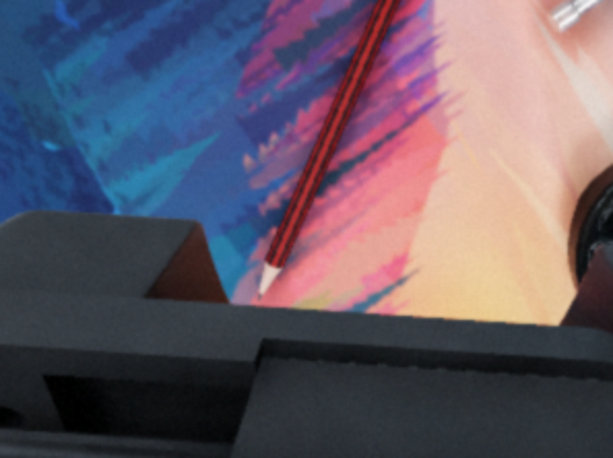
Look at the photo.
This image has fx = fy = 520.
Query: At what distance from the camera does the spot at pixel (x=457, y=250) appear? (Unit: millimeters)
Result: 211 mm
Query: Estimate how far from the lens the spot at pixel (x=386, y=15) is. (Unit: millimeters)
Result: 184 mm
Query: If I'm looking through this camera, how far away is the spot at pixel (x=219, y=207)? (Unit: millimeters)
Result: 228 mm
